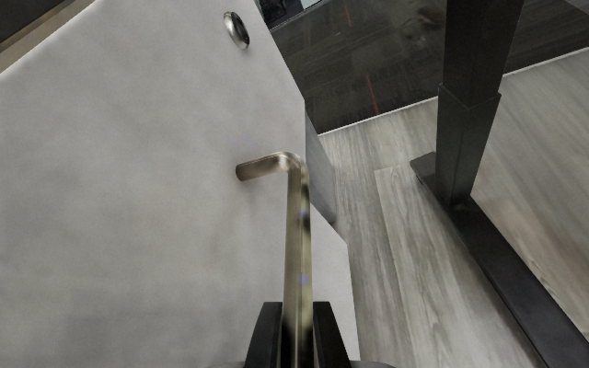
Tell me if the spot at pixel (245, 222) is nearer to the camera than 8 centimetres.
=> No
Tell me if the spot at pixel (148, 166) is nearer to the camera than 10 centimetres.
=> Yes
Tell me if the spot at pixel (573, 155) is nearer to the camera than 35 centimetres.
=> No
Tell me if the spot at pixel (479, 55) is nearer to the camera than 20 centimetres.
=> No
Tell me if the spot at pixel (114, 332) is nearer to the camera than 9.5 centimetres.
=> Yes
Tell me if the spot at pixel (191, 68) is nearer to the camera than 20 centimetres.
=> Yes
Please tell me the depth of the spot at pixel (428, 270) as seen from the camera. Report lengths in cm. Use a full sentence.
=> From the viewpoint of this photo, the spot at pixel (428, 270) is 66.9 centimetres away.
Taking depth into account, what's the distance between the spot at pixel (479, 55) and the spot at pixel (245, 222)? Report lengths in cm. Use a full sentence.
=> The distance separating the spot at pixel (479, 55) and the spot at pixel (245, 222) is roughly 37.3 centimetres.
